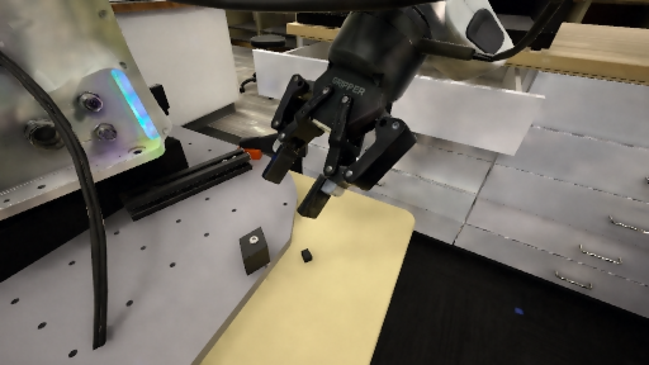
Question: How far away from the viewer does the slotted rail at (227, 170) sit? (in cm) No need to be exact. Use a full sentence.
Answer: The slotted rail at (227, 170) sits 36 cm from the camera.

Question: Of the black block at (251, 262) and the counter drawer at (465, 169), which is a longer way from the camera? Use a full sentence.
Answer: Checking the black block at (251, 262) against the counter drawer at (465, 169), the farther from the camera turns out to be the counter drawer.

Question: Depth to the spot at (337, 354), please. (in cm) No need to be exact. Use a full sentence.
Answer: The distance from the camera to the spot at (337, 354) is 21 cm.

Question: Can you measure the spot at (77, 279) to the black block at (251, 262)? (in cm) No need to be exact. Use a full sentence.
Answer: Measured in 3D, the distance from the spot at (77, 279) to the black block at (251, 262) is 16 cm.

Question: quick q: the spot at (99, 256) farther from cam than the spot at (189, 238)?
Answer: nope

Question: the depth at the spot at (347, 52)? (in cm) No need to be exact. Use a full sentence.
Answer: The spot at (347, 52) lies at roughly 20 cm from the camera.

